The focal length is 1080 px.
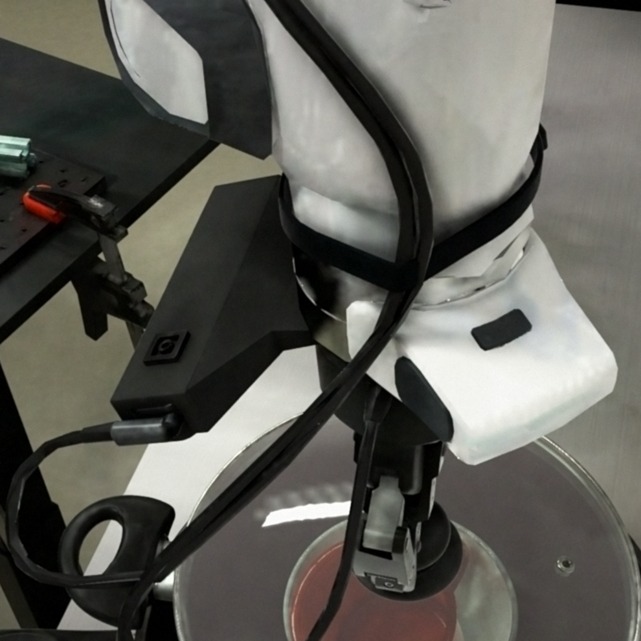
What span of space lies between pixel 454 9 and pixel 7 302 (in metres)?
0.632

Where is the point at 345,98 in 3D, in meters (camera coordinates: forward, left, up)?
(0.310, -0.007, 0.063)

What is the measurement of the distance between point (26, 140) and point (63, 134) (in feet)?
0.233

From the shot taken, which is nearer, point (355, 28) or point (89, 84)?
point (355, 28)

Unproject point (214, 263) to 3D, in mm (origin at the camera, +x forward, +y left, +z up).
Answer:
(443, 43, 23)

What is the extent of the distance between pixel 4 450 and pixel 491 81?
32.81 inches

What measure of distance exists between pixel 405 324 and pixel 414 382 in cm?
2.1

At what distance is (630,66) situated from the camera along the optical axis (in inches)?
44.47

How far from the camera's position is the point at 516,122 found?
1.089ft

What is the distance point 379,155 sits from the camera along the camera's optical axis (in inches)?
12.91

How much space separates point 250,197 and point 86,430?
12.9 centimetres

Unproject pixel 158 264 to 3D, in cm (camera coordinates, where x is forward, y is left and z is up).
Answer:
(232.3, 34.8, 12.0)

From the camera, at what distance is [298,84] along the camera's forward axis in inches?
13.10

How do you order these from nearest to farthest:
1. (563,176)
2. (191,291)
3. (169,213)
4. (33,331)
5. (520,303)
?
(520,303) < (191,291) < (563,176) < (33,331) < (169,213)

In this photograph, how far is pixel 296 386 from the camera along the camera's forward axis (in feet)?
2.739

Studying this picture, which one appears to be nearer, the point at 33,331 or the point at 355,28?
the point at 355,28

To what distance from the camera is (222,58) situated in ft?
1.135

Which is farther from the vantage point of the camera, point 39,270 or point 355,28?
point 39,270

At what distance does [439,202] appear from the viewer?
342mm

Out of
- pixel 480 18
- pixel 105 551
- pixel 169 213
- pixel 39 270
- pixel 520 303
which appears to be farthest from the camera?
pixel 169 213

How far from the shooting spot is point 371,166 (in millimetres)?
333

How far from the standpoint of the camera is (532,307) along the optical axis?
0.376 metres

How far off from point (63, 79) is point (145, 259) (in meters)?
1.273
